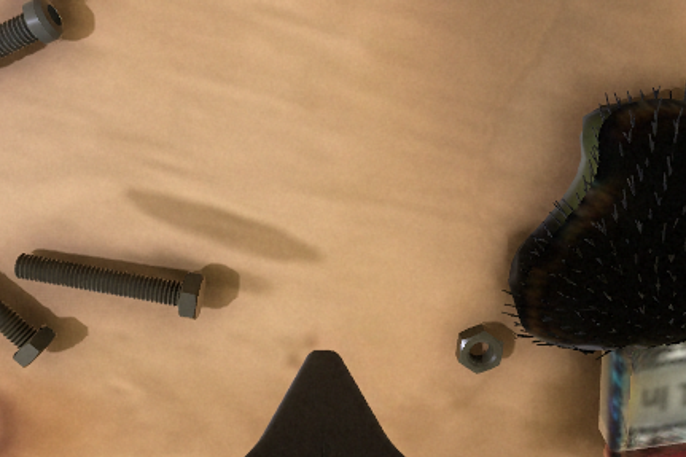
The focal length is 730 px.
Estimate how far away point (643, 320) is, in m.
0.144
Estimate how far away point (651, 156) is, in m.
0.136
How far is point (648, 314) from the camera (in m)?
0.142
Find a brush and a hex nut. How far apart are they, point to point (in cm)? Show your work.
Brush: at (632, 238), depth ≈ 13.6 cm
Hex nut: at (473, 362), depth ≈ 17.2 cm
Gap across the image ≈ 3.6 cm
Depth gap = 17.2 - 13.6 = 3.6 cm
Distance = √(gap across the image² + depth gap²) = √(3.6² + 3.6²) = 5.1 cm
